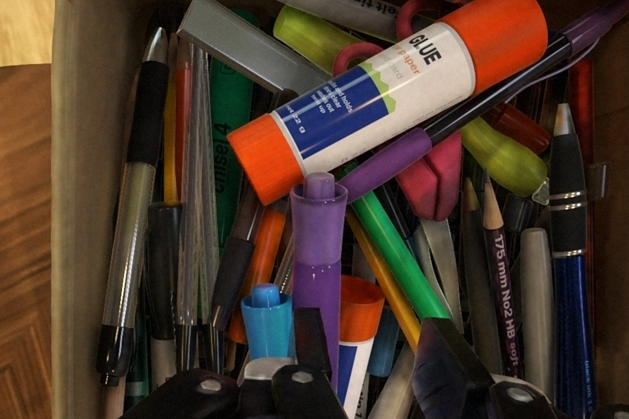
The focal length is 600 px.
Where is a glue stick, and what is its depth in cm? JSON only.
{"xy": [439, 66], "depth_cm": 18.6}
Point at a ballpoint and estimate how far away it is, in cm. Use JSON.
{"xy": [573, 347], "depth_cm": 21.3}
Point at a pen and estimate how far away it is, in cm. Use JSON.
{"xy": [572, 32], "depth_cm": 20.7}
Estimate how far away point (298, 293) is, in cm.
20.1
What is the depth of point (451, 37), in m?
0.19
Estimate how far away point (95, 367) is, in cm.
21.1
